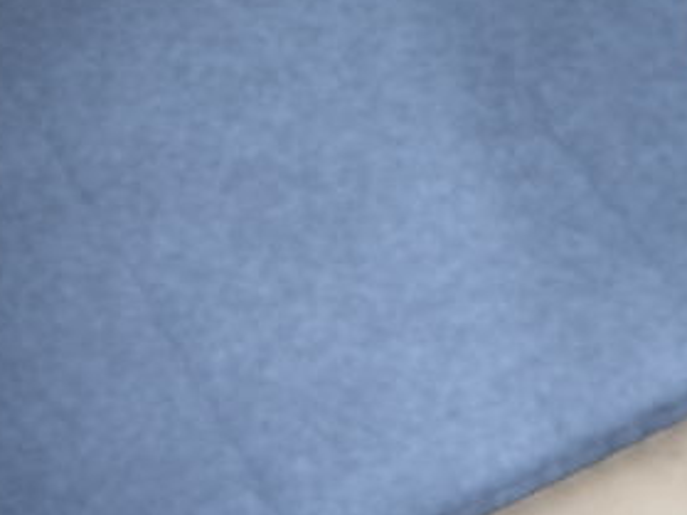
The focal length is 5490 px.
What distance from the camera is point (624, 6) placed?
93.6 centimetres

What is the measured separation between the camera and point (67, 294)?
90.6cm

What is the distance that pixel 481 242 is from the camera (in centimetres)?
90.4

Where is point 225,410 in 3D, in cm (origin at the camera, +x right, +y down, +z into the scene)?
(-1.9, 2.5, 88.8)

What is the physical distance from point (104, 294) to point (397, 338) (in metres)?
0.050

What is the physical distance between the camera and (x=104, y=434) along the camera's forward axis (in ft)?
2.905

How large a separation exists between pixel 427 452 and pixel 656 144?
7.4 centimetres

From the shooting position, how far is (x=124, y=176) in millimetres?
921

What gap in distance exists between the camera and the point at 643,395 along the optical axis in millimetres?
880

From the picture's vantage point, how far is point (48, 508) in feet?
2.877

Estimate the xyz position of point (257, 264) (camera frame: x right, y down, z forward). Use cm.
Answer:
(-1.4, 0.1, 90.6)

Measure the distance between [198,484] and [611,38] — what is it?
11.4 cm

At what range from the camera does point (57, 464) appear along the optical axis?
2.895 ft

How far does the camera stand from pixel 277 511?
874mm

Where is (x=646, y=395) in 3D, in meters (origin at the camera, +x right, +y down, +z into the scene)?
(0.049, 0.022, 0.880)
